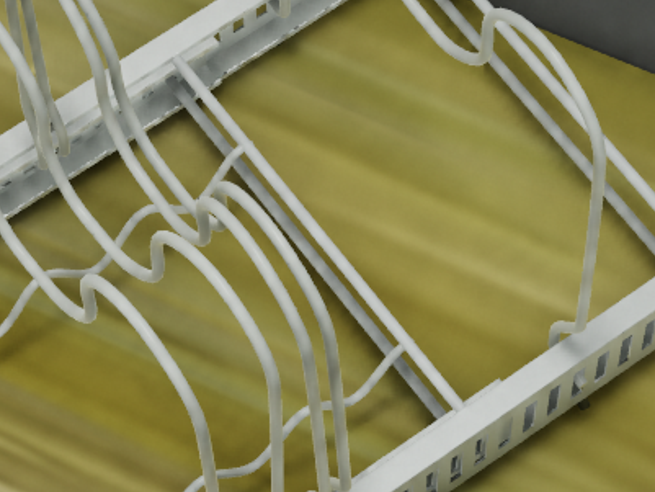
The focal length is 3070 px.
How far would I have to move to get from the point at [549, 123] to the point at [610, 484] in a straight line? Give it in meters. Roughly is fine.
I get 0.13 m.
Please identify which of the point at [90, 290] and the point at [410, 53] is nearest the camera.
It looks like the point at [90, 290] is nearer.
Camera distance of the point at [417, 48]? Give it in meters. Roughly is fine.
Approximately 1.09 m.
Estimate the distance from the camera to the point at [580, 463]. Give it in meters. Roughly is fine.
Estimated at 1.02 m.
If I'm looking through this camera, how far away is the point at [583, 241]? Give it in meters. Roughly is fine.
Close to 1.06 m.
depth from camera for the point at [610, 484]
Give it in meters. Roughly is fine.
It's roughly 1.01 m from the lens.
